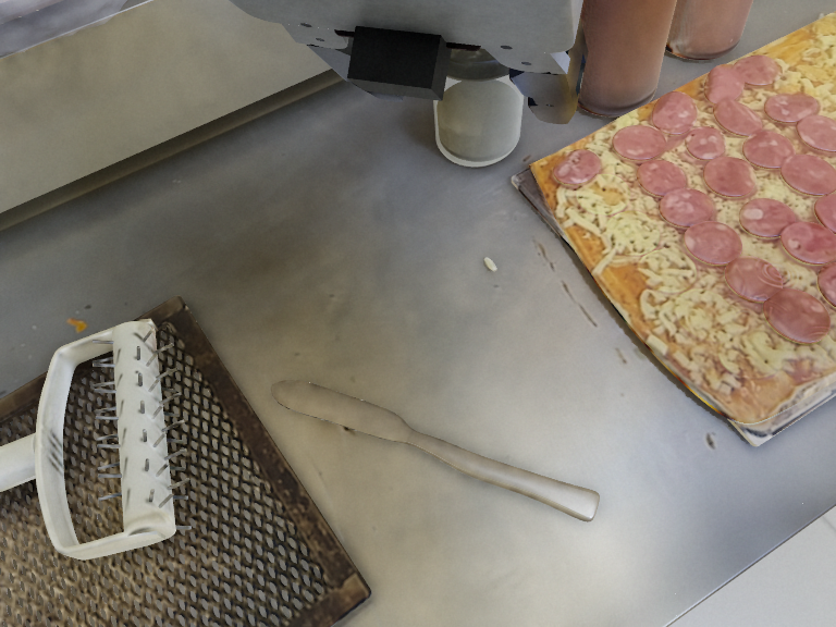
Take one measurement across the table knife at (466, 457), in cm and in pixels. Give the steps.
True size ≈ 20.7 cm
Edge pixels: (272, 384), (597, 507)
Apparent size = √((597 − 272)² + (507 − 384)²) = 347 px
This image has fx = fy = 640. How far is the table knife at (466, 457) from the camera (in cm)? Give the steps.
Depth = focal length × true size / apparent size = 640 × 20.7 / 347 = 38.2 cm
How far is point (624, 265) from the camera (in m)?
0.42
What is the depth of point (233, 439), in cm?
38.8
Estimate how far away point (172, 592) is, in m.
0.34
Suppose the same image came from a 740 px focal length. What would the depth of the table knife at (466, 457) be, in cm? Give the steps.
Depth = focal length × true size / apparent size = 740 × 20.7 / 347 = 44.1 cm
